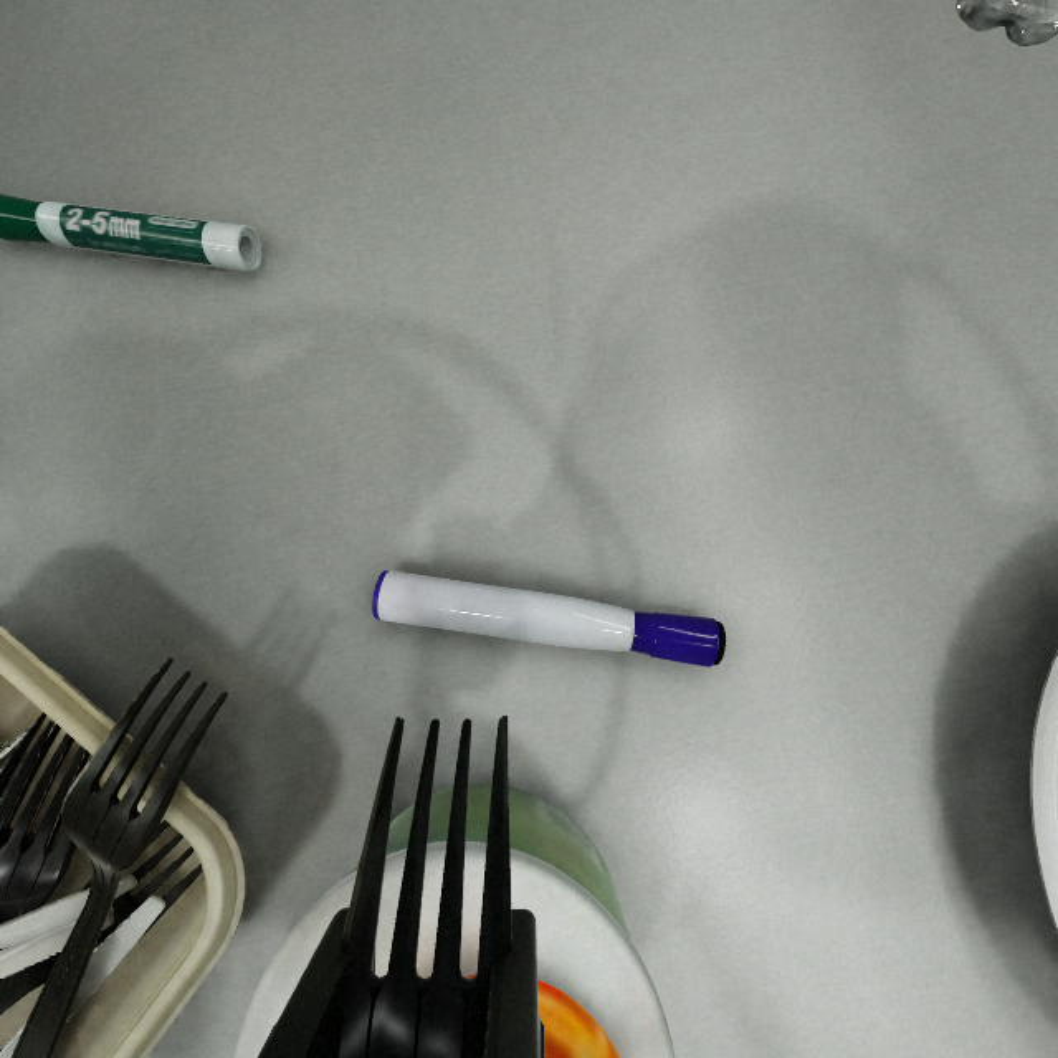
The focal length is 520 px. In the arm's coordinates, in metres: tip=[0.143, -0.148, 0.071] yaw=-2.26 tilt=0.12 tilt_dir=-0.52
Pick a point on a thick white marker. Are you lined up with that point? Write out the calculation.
Thick white marker: at (486, 610)
Going straight down, the gripper lands at: (465, 873)
Error right in the image ≈ 0.000 m
Error up in the image ≈ 0.065 m
Image right, in the arm's axes = (cos(yaw), sin(yaw)) = (cos(-2.26), sin(-2.26)) = (-0.636, -0.772)
Image up, in the arm's axes = (-sin(yaw), cos(yaw)) = (0.772, -0.636)
Move = error right * image right + error up * image up = 0.000 * (-0.636, -0.772) + 0.065 * (0.772, -0.636) = (0.050, -0.041) m
Goal = tip + move = (0.143, -0.148) + (0.050, -0.041) = (0.193, -0.189) m
Length of the move = sqrt(0.050^2 + (-0.041)^2) = 0.065 m
Lined up (within 0.02 m)? 0.065 >= 0.02, so no
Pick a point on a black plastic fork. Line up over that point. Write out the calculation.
Black plastic fork: at (30, 870)
Going straight down, the gripper lands at: (465, 873)
Error right in the image ≈ -0.150 m
Error up in the image ≈ -0.020 m
Image right, in the arm's axes = (cos(yaw), sin(yaw)) = (cos(-2.26), sin(-2.26)) = (-0.636, -0.772)
Image up, in the arm's axes = (-sin(yaw), cos(yaw)) = (0.772, -0.636)
Move = error right * image right + error up * image up = -0.150 * (-0.636, -0.772) + (-0.020) * (0.772, -0.636) = (0.080, 0.129) m
Goal = tip + move = (0.143, -0.148) + (0.080, 0.129) = (0.223, -0.019) m
Length of the move = sqrt(0.080^2 + 0.129^2) = 0.152 m
Lined up before moving (within 0.02 m)? 0.152 >= 0.02, so no
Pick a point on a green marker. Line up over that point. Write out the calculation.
Green marker: at (194, 242)
Going straight down, the gripper lands at: (465, 873)
Error right in the image ≈ -0.127 m
Error up in the image ≈ 0.220 m
Image right, in the arm's axes = (cos(yaw), sin(yaw)) = (cos(-2.26), sin(-2.26)) = (-0.636, -0.772)
Image up, in the arm's axes = (-sin(yaw), cos(yaw)) = (0.772, -0.636)
Move = error right * image right + error up * image up = -0.127 * (-0.636, -0.772) + 0.220 * (0.772, -0.636) = (0.251, -0.042) m
Goal = tip + move = (0.143, -0.148) + (0.251, -0.042) = (0.394, -0.190) m
Length of the move = sqrt(0.251^2 + (-0.042)^2) = 0.254 m
Lined up before moving (within 0.02 m)? 0.254 >= 0.02, so no
